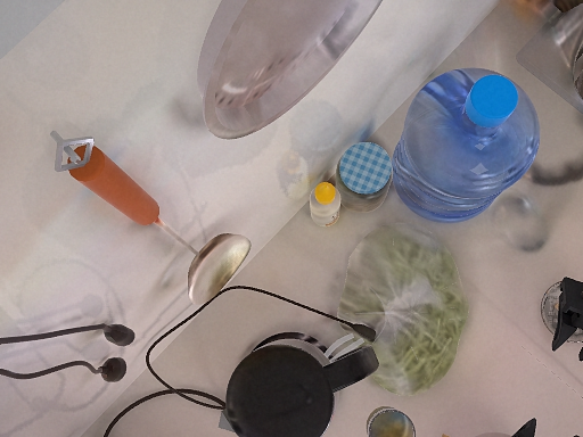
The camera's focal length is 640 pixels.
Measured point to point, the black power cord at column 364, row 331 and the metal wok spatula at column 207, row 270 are thirty-two centimetres apart.
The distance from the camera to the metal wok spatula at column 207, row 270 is seventy-seven centimetres.
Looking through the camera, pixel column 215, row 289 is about eighty centimetres away.
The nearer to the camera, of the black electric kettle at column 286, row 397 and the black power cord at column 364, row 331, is the black electric kettle.
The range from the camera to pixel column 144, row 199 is forty-eight centimetres.
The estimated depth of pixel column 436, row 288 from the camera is one hundred centimetres.
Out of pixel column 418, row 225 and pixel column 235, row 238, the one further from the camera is pixel column 418, row 225.
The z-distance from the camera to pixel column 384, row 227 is one hundred six centimetres.
